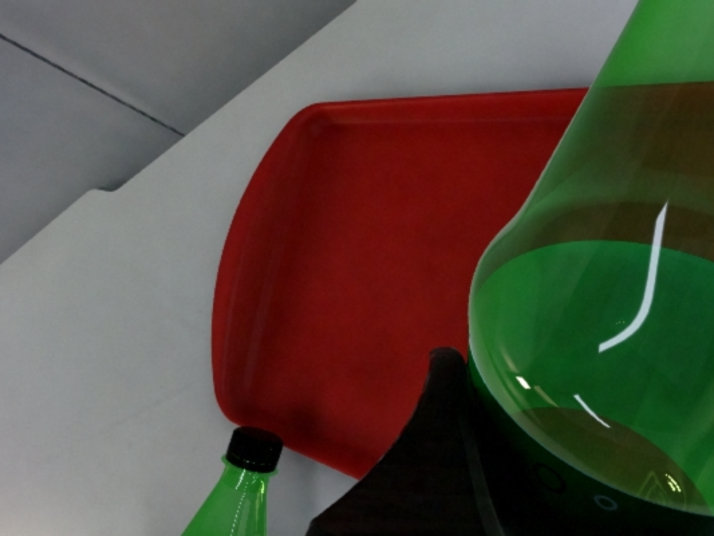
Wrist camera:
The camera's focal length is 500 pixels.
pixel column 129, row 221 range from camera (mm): 539
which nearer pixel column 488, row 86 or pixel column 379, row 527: pixel column 379, row 527
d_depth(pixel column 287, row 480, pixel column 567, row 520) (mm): 283
